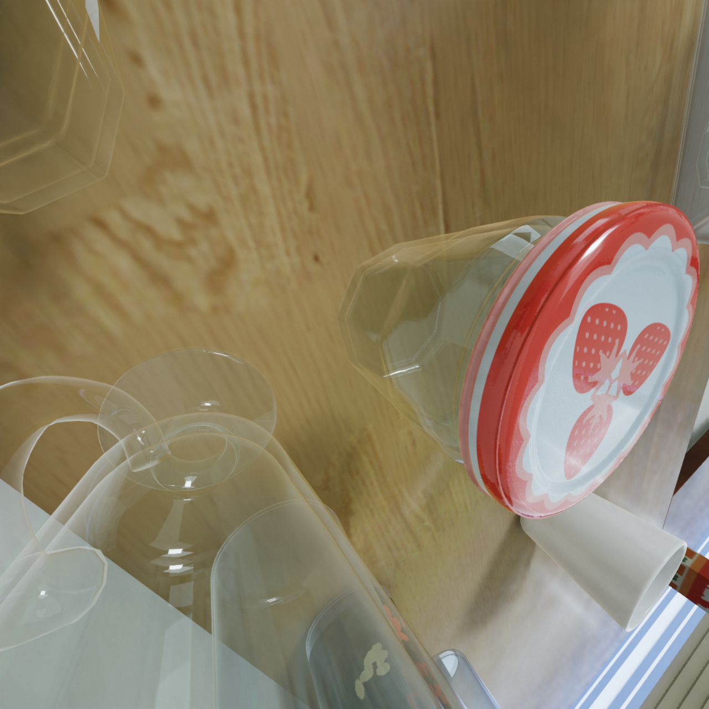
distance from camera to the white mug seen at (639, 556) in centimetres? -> 21
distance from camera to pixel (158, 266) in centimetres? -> 10
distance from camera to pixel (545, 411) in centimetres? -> 6
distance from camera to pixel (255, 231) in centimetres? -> 11
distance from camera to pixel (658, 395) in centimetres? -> 9
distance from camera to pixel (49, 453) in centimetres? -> 10
